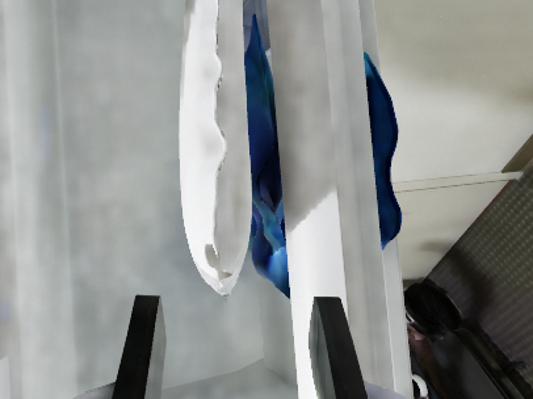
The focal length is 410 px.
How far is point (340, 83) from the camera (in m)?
0.176
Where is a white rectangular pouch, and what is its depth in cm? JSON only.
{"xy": [202, 156], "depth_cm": 13.0}
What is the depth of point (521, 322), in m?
1.424
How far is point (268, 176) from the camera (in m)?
0.168
